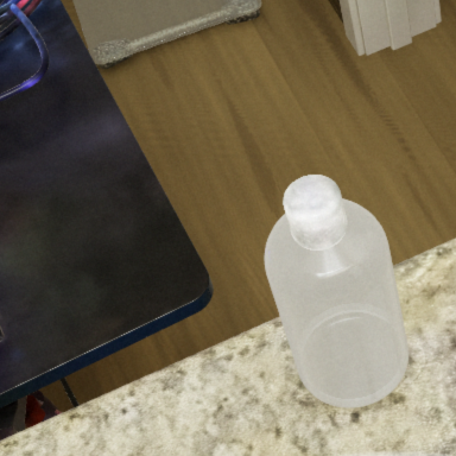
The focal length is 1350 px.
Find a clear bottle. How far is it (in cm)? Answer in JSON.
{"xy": [365, 365], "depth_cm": 74.5}
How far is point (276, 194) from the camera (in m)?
1.980
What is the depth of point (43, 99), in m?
1.136
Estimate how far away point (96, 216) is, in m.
1.051
